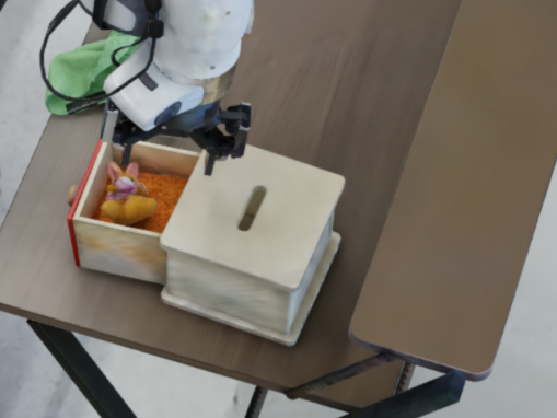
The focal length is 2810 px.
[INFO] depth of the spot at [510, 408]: 3.68 m
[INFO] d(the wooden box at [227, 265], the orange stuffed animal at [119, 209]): 0.14 m
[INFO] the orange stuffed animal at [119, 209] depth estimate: 2.89 m
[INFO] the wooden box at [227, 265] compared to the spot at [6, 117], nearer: The wooden box at [227, 265]
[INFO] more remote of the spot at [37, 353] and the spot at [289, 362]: The spot at [37, 353]
